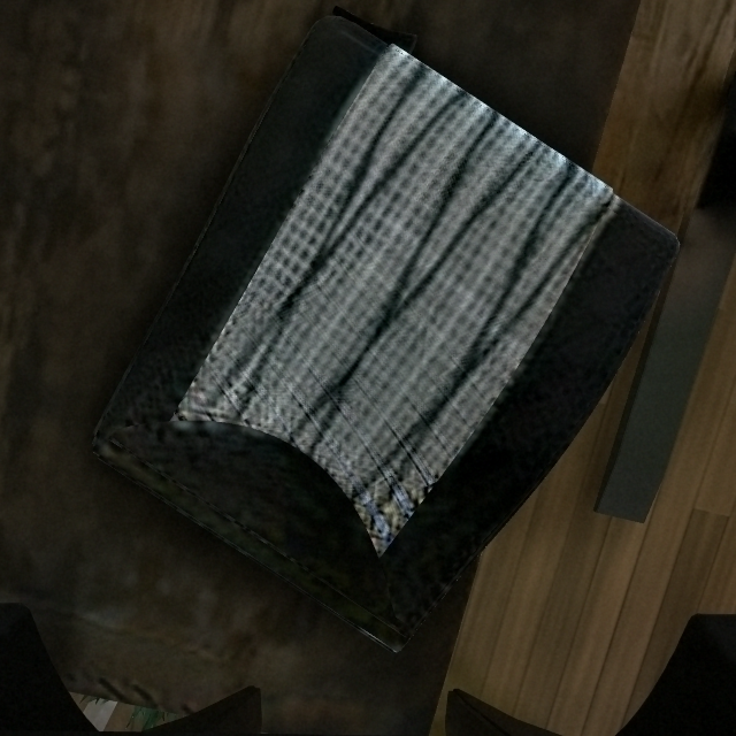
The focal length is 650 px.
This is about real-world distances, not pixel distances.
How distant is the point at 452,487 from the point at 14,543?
116 mm

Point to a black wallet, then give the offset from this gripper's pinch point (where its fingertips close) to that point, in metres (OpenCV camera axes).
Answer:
[298,412], offset (-0.012, -0.067, -0.007)

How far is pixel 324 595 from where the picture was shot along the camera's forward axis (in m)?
0.15

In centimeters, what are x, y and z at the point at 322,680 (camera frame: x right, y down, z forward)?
(-1.2, 8.5, 17.6)

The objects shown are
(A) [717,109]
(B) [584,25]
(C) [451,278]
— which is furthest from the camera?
(A) [717,109]

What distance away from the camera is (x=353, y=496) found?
5.64 inches

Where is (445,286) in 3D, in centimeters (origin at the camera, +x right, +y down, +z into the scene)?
(1.6, -1.6, 13.2)

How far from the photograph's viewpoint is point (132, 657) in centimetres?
17.5

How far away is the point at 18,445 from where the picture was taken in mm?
166

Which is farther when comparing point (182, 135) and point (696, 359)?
point (696, 359)

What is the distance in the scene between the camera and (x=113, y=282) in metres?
0.16

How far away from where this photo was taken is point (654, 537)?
3.185 feet

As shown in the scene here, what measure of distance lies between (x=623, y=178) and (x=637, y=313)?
85.4 cm

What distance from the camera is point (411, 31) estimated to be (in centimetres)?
15.2

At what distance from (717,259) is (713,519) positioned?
0.39 metres

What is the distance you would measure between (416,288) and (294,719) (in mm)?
125

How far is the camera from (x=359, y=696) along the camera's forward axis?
17.7cm

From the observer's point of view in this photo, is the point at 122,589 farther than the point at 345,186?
Yes
